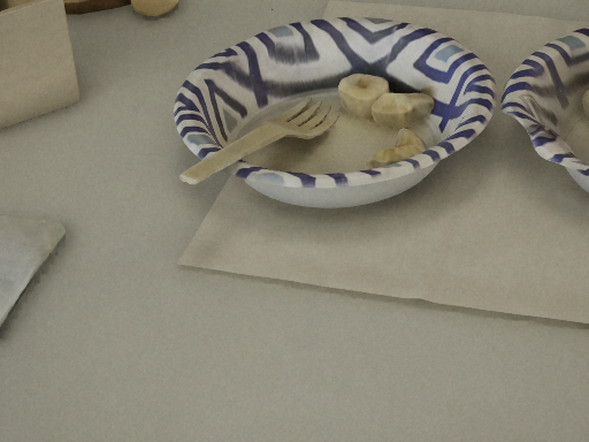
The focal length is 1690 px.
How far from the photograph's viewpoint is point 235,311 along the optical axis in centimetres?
72.6

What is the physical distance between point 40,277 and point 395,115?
7.52 inches

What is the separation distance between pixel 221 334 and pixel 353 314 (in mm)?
57

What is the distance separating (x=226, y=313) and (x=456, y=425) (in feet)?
0.396

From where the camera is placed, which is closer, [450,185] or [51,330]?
[51,330]

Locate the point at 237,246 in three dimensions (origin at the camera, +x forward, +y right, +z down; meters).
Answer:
(0.760, -0.026, 0.012)

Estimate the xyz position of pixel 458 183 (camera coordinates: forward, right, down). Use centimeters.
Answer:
(78.6, 7.6, -1.7)

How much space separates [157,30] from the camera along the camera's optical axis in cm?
93.1

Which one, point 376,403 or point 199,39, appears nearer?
point 376,403

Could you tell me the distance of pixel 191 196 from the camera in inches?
31.45

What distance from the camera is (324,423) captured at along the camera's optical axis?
0.665m

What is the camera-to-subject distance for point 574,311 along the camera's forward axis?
2.307 ft

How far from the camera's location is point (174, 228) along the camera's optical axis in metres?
0.779

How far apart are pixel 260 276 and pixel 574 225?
0.142 metres

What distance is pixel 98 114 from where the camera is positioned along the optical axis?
865 millimetres

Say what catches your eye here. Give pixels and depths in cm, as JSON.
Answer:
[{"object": "fork", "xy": [201, 169], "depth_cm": 72.6}]

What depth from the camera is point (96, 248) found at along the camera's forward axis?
0.771 m

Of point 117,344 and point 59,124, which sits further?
point 59,124
